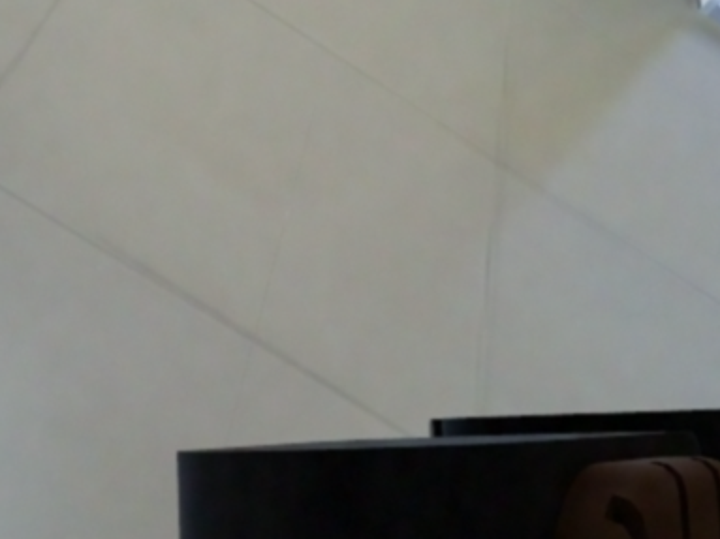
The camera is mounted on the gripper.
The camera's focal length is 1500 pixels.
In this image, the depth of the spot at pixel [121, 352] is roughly 50 inches.
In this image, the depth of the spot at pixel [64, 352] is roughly 48 inches.
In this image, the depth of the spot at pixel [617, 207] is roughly 81 inches.
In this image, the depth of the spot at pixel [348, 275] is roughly 61 inches.
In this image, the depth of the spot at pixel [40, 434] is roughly 45 inches.
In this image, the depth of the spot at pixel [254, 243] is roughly 59 inches.
